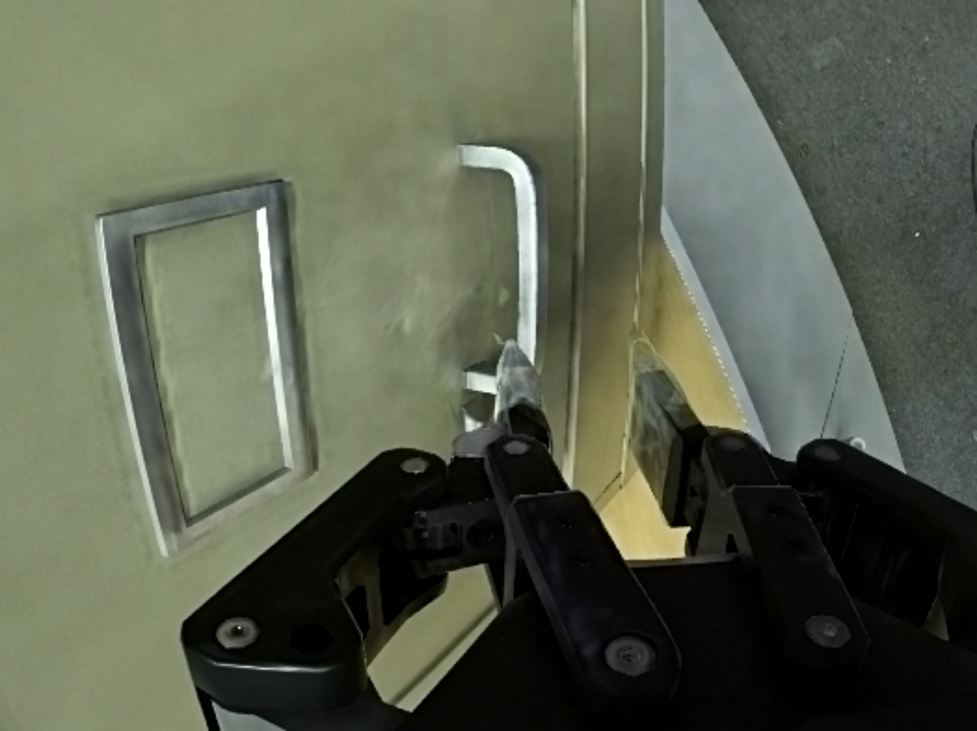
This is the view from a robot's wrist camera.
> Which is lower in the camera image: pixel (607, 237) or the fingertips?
The fingertips are lower in the camera image.
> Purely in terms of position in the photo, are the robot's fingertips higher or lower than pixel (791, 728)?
The robot's fingertips are higher in the photo.
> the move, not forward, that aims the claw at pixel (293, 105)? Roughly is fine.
Left by 7 centimetres, up by 7 centimetres.
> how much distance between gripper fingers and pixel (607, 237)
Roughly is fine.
19 centimetres.
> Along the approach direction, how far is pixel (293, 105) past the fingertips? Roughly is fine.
1 centimetre.
